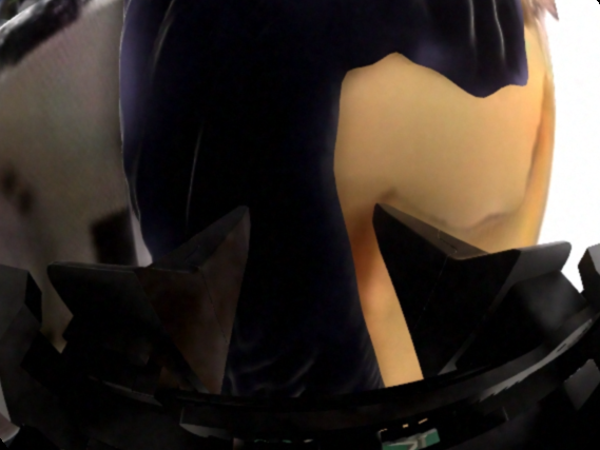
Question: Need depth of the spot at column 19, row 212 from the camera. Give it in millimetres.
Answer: 75mm.

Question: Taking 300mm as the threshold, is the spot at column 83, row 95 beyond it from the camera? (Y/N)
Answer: N.

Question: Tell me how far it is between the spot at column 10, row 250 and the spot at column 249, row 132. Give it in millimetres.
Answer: 144mm.

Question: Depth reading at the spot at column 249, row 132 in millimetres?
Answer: 111mm.

